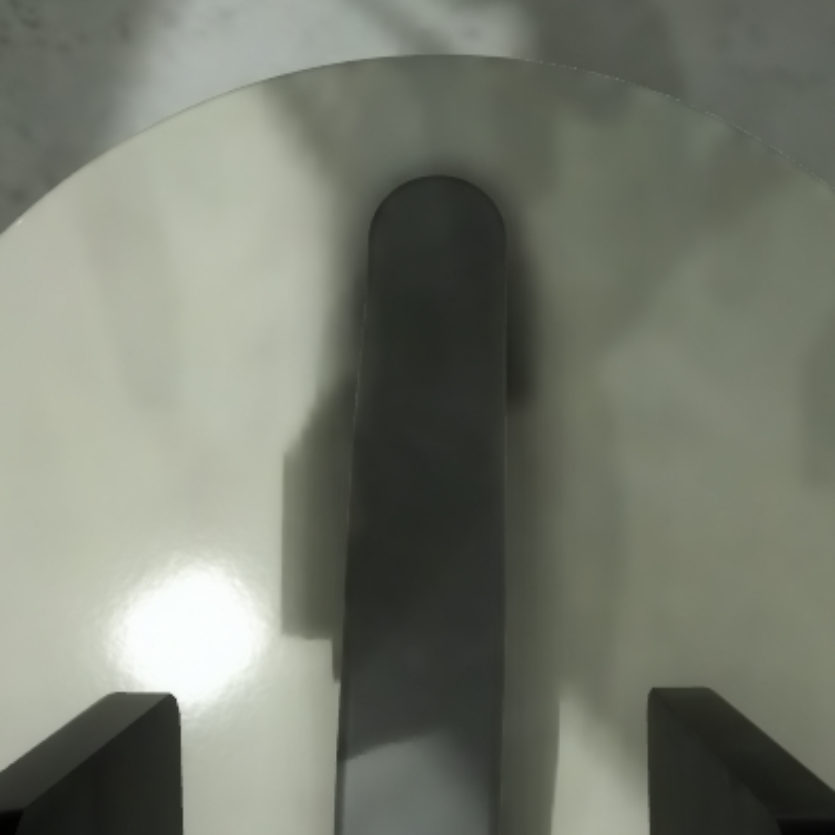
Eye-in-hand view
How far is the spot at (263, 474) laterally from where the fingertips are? About 26 mm left.
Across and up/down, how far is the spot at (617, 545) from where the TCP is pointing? 30 mm right and 21 mm up.
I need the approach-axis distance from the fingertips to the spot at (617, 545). 42 mm ahead.
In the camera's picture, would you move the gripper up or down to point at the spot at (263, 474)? Camera frame says up.
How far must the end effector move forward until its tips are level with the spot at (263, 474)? Around 44 mm to go.
